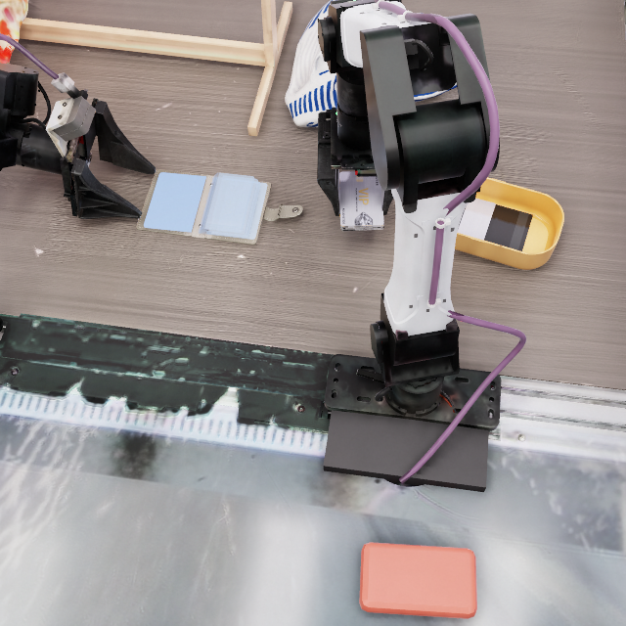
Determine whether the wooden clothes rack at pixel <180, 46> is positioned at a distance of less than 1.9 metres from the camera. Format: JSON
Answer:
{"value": true}
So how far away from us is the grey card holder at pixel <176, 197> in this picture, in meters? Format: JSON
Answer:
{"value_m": 1.15}
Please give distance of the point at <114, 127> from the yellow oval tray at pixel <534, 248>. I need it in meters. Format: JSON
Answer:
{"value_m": 0.57}
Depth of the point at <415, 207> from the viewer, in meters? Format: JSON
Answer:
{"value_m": 0.69}
